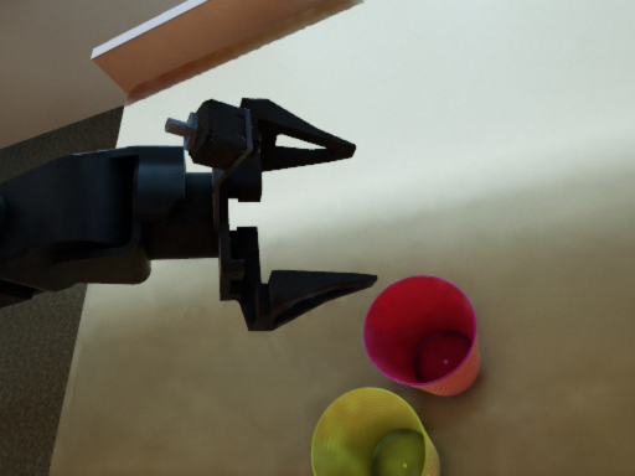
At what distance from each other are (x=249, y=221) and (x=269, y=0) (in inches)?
13.40

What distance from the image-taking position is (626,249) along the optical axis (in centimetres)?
39.3

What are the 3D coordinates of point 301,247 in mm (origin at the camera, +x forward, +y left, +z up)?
(527, 16, -9)

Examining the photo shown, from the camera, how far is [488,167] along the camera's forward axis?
1.568 feet

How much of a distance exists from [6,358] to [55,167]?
1.757 m

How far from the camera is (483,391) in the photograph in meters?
0.390

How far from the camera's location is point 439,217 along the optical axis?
0.475m

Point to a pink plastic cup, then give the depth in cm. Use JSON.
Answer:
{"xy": [437, 331], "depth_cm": 42.5}

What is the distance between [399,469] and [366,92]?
393 mm

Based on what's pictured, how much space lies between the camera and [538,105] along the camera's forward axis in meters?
0.486

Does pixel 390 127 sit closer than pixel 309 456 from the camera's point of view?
No

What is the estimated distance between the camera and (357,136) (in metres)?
0.565

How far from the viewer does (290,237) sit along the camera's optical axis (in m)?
0.539

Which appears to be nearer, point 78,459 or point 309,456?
point 309,456

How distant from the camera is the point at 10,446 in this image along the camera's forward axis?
156.5 centimetres

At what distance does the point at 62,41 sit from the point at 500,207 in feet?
6.473

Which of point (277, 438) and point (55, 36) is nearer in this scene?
point (277, 438)

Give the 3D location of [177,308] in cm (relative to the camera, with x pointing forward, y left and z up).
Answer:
(56.0, 14.9, -7.5)
